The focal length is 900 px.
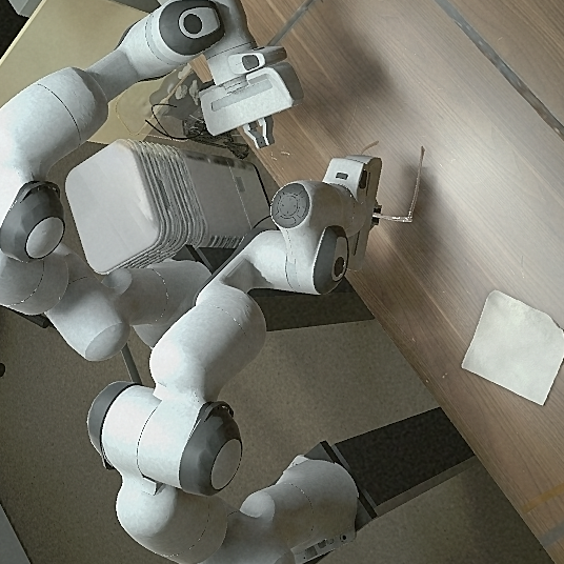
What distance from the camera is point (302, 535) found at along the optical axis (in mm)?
1552

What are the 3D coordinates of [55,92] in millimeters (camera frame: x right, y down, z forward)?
(-320, -268, 1267)

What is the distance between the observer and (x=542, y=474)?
5.000ft

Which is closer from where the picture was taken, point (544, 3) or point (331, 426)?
point (544, 3)

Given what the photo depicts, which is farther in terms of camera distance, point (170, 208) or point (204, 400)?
point (170, 208)

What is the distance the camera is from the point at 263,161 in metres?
1.808

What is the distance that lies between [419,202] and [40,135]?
0.702 meters

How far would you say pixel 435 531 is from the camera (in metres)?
2.561

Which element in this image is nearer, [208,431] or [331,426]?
[208,431]

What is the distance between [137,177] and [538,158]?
115.6 cm

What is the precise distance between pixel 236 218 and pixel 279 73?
1216mm

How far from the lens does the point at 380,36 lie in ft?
5.472

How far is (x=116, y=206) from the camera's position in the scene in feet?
7.810

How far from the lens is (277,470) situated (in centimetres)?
283.6

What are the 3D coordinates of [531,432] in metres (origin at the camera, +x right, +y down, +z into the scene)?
(0.423, 0.255, 1.532)

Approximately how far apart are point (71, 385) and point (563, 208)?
2.243 metres

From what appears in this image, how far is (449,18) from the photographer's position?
159.6cm
